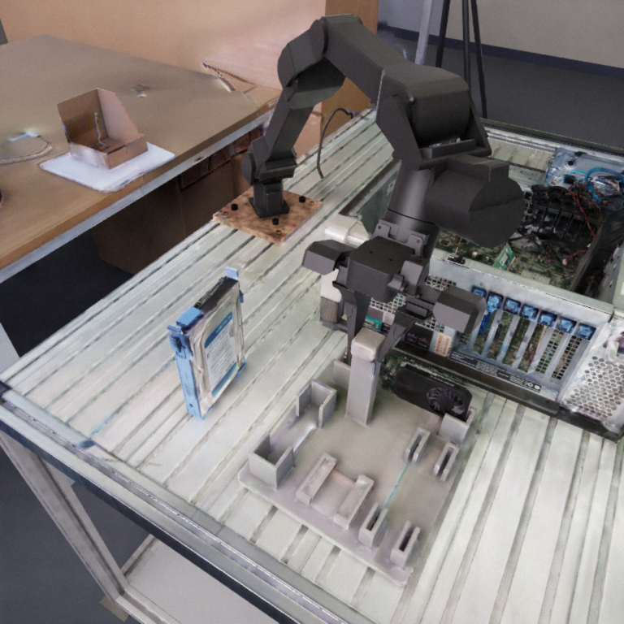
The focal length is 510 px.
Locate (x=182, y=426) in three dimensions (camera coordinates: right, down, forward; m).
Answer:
(-0.164, 0.145, 0.645)

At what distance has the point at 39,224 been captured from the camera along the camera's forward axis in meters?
1.079

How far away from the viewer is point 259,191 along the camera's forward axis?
3.067ft

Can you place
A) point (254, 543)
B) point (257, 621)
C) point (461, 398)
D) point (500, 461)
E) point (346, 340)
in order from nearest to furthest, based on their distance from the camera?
1. point (254, 543)
2. point (461, 398)
3. point (500, 461)
4. point (346, 340)
5. point (257, 621)

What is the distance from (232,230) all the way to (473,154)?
1.919ft

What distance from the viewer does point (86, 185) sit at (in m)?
1.197

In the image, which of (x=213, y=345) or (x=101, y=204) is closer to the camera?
(x=213, y=345)

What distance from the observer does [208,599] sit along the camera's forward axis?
1110 mm

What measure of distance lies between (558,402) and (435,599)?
0.964ft

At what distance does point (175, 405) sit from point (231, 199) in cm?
143.1

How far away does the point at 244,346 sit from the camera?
28.84 inches

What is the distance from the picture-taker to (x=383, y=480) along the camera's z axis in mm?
575

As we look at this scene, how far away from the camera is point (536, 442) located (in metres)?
0.626

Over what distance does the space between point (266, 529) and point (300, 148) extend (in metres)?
1.480

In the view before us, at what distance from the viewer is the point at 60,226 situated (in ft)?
3.565

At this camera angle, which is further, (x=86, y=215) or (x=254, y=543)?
(x=86, y=215)

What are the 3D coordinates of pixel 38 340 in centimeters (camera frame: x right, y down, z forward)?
(-100.1, 10.6, 186.5)
